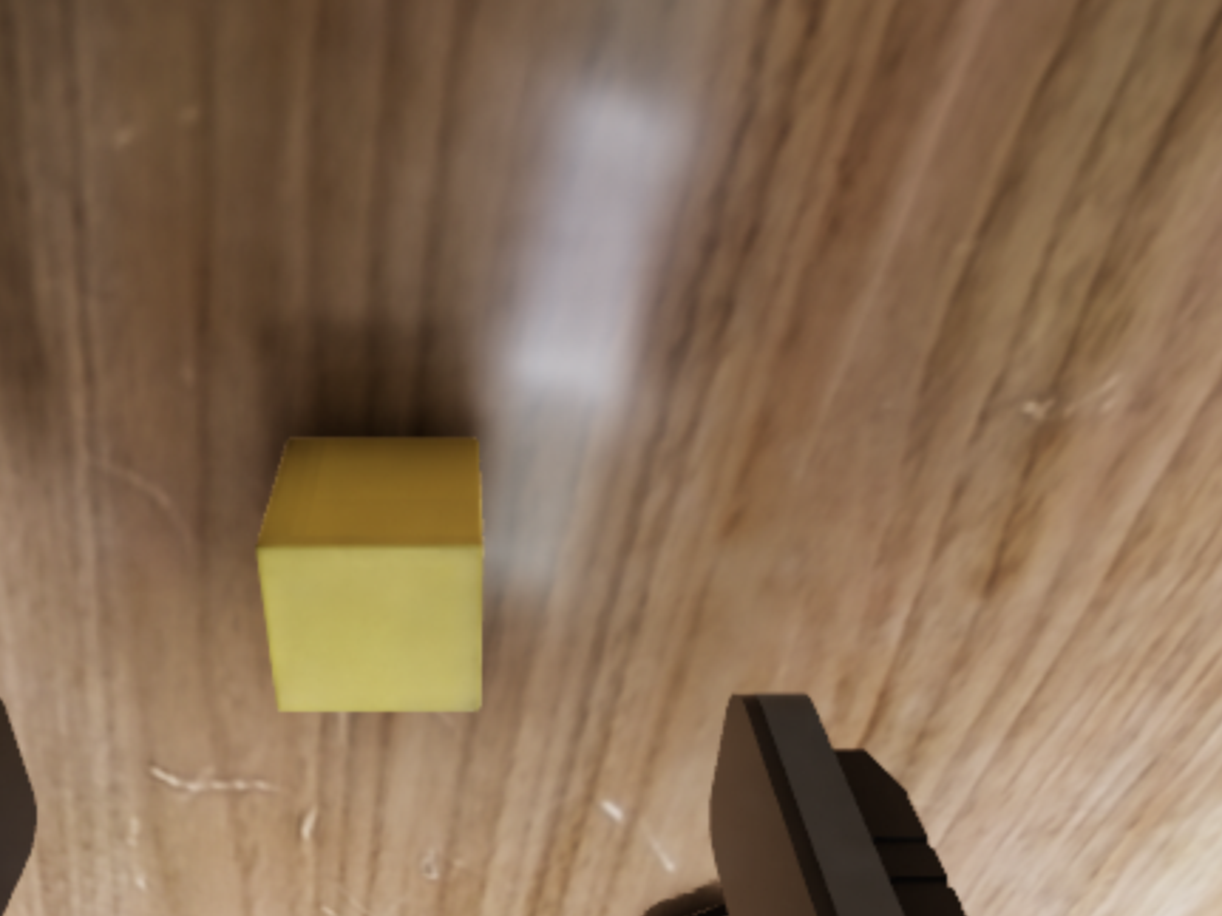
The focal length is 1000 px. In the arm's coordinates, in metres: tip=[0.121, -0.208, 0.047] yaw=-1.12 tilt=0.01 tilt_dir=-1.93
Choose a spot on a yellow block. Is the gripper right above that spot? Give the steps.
Yellow block: at (398, 531)
Going straight down, the gripper lands at: (380, 636)
Offset right in the picture: about 0.002 m
Offset up in the picture: about 0.013 m
Picture right, in the arm's axes = (cos(yaw), sin(yaw)) = (cos(-1.12), sin(-1.12)) = (0.436, -0.900)
Picture up, in the arm's axes = (-sin(yaw), cos(yaw)) = (0.900, 0.436)
Move = offset right * picture right + offset up * picture up = 0.002 * (0.436, -0.900) + 0.013 * (0.900, 0.436) = (0.013, 0.004) m
Target = tip + move = (0.121, -0.208) + (0.013, 0.004) = (0.134, -0.204) m
Length of the move = sqrt(0.013^2 + 0.004^2) = 0.014 m
Lined up (within 0.02 m)? 0.014 < 0.02, so yes
